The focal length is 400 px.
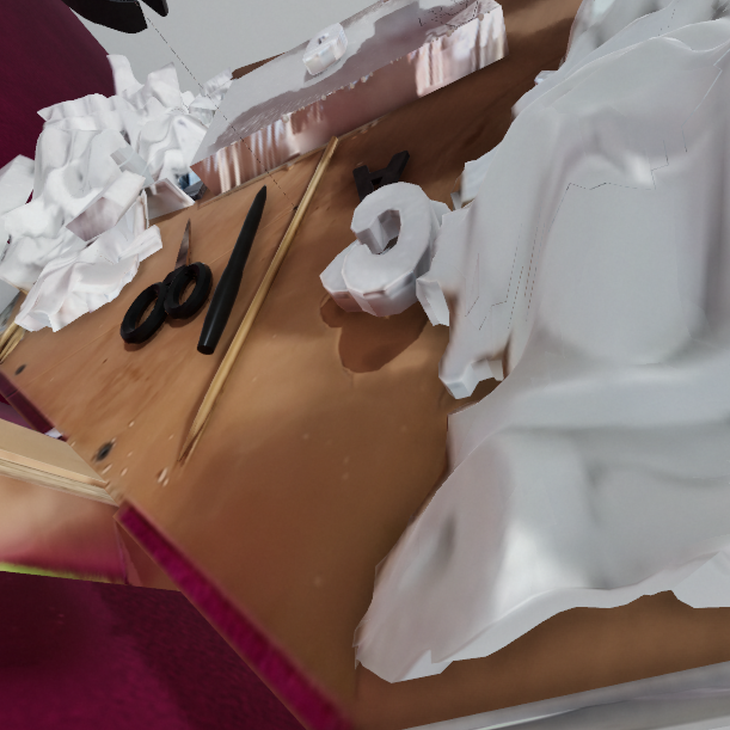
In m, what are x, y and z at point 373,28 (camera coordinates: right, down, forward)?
(0.008, -0.290, 0.311)

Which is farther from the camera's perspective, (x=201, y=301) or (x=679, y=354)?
(x=201, y=301)

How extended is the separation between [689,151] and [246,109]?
14.10 inches

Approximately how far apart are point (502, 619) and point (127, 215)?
382mm

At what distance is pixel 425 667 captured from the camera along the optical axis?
86mm

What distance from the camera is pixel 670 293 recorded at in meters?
0.080

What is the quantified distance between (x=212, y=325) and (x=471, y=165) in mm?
148

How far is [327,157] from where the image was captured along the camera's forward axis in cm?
27.1

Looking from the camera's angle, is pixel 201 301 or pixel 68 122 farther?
pixel 68 122

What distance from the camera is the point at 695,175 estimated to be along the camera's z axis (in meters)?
0.074

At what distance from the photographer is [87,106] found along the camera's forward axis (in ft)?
1.300

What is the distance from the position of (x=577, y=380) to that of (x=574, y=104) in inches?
2.63

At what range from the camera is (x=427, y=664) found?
86mm

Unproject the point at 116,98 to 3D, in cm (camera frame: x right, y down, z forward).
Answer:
(-24.9, -27.4, 40.1)

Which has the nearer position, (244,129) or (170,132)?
(244,129)

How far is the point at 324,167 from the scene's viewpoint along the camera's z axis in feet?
0.873

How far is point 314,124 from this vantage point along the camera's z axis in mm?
283
